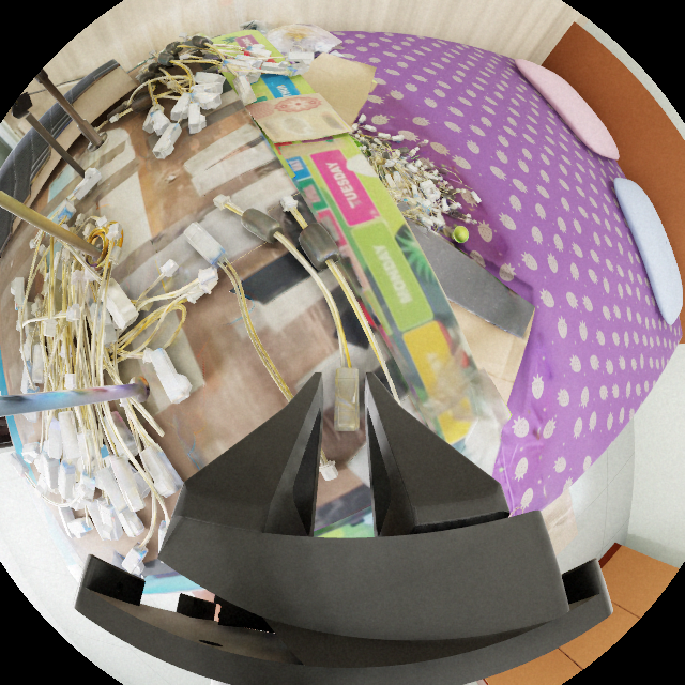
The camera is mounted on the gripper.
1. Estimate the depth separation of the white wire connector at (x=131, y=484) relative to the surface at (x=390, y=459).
about 3.9 cm
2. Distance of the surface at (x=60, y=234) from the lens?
about 8.5 cm
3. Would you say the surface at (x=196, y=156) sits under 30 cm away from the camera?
yes
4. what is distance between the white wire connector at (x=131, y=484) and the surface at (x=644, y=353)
about 115.5 cm
